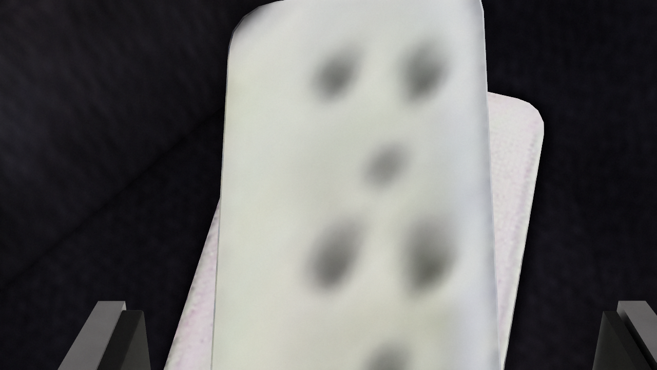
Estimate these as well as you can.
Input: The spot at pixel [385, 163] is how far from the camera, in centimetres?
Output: Its depth is about 13.8 centimetres.
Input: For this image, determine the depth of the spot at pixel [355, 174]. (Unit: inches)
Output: That's 5.4 inches.
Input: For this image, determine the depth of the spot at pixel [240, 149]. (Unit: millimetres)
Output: It's roughly 139 millimetres from the lens.
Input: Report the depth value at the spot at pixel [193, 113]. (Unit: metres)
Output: Roughly 0.205 metres from the viewpoint.
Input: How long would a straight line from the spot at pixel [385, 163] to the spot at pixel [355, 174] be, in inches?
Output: roughly 0.2 inches
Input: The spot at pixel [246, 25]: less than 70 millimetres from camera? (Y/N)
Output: N
